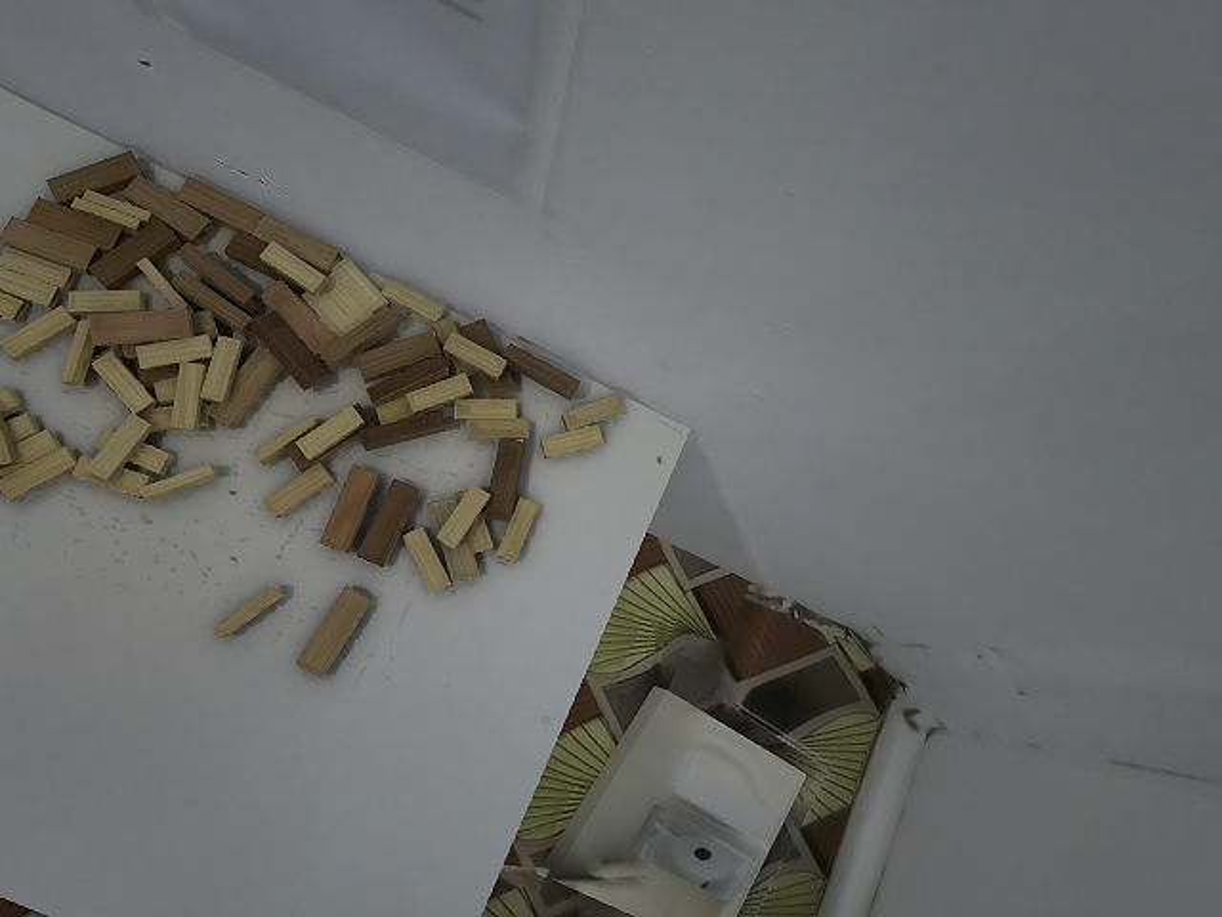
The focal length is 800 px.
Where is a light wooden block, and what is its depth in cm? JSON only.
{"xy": [325, 646], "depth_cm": 60.1}
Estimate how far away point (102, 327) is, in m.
0.592
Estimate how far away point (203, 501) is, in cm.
61.8
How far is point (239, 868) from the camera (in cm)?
57.4
